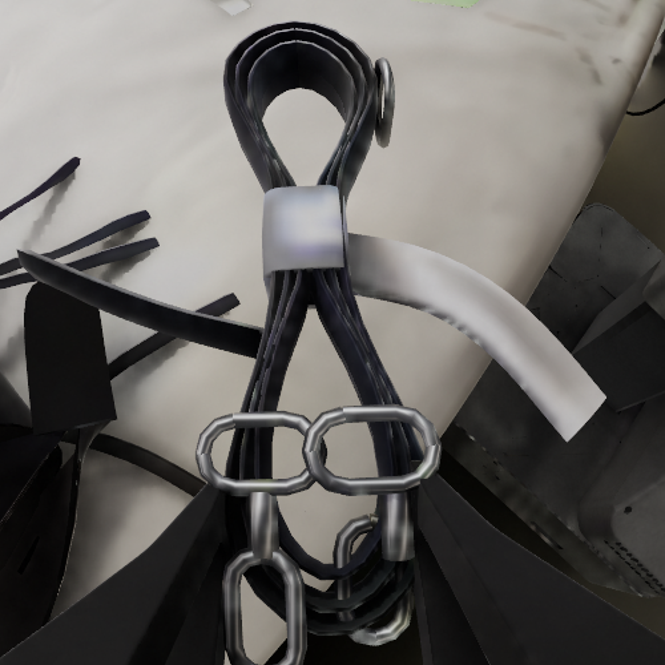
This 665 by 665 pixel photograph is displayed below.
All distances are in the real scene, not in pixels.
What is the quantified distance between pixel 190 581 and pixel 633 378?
0.703 metres

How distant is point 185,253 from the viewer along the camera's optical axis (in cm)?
26.9

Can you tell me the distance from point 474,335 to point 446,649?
8.0cm

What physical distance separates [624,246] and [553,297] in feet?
0.613

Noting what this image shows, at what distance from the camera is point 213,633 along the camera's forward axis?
0.288 feet

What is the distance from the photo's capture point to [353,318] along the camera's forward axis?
0.121 metres

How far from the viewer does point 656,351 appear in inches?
21.75

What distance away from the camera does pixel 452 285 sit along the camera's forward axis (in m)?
0.143

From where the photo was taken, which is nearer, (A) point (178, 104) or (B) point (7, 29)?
(A) point (178, 104)

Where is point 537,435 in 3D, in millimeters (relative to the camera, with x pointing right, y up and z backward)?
(303, -146, -714)

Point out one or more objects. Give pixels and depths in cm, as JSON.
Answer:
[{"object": "looped black strap", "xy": [307, 250], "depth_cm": 12.5}]

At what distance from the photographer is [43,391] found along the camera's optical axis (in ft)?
0.629

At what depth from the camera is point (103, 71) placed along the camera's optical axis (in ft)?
1.055

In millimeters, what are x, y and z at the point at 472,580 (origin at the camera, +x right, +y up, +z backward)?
(20, -34, -64)

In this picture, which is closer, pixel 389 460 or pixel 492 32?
pixel 389 460

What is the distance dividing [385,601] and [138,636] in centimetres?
6.1

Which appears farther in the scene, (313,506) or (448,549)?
(313,506)

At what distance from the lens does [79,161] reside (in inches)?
11.55
